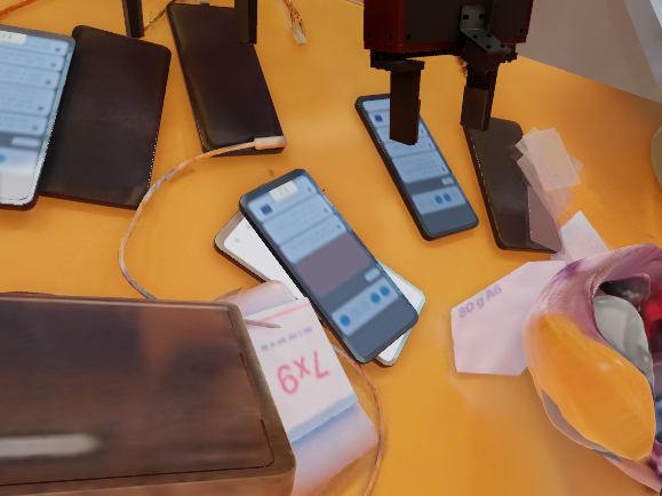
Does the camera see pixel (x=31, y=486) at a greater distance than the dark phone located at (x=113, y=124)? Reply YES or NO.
NO.
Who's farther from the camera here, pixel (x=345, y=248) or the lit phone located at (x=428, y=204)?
lit phone located at (x=428, y=204)
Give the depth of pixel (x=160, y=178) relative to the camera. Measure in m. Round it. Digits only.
0.38
